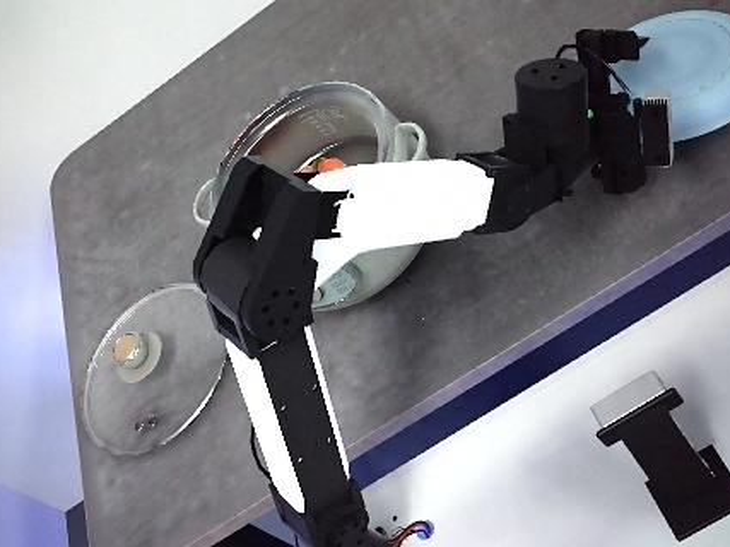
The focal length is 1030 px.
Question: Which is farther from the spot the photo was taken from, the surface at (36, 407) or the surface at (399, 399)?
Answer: The surface at (36, 407), it's more distant.

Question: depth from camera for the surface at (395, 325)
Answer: 114.0 cm, roughly.

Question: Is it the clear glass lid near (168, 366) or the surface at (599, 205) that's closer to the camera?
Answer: That's the surface at (599, 205).

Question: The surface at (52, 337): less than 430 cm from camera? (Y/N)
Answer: Y

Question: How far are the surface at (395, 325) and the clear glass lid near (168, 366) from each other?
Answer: It comes to 30.1 cm.

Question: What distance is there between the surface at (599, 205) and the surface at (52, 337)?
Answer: I get 122.5 cm.

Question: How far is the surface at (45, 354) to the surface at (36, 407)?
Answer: Around 16.1 cm.

